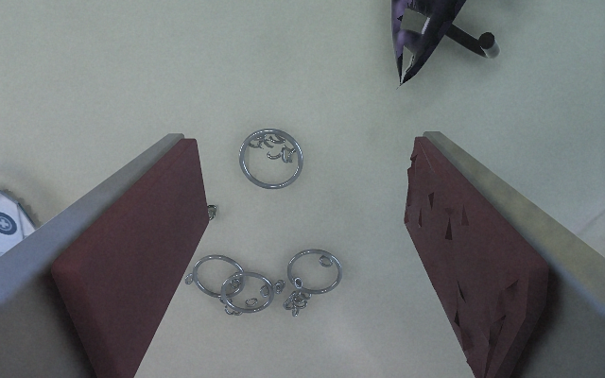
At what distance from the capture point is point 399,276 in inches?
6.33

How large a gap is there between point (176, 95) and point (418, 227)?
4.09 inches

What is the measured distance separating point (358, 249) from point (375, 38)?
88mm

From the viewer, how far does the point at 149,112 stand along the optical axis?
0.135 m

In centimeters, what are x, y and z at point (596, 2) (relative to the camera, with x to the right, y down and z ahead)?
(9.4, -6.0, 10.9)

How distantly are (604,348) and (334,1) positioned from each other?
115 millimetres

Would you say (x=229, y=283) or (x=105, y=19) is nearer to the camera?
(x=105, y=19)

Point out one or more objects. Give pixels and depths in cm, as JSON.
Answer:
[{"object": "black hair clip", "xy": [410, 40], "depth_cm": 9.5}, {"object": "key ring", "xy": [298, 171], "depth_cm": 13.9}]

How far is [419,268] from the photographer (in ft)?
0.519

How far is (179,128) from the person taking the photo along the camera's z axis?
5.38 inches

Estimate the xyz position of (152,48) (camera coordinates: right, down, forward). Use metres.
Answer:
(-0.054, -0.051, 0.124)

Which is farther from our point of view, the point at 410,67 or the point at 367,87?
the point at 367,87

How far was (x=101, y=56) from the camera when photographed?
0.127 m

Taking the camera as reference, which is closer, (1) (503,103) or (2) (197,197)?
(2) (197,197)

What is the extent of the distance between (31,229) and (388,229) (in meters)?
0.163

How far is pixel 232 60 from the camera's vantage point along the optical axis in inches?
4.89

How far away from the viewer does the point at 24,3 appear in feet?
0.395

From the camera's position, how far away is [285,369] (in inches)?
7.62
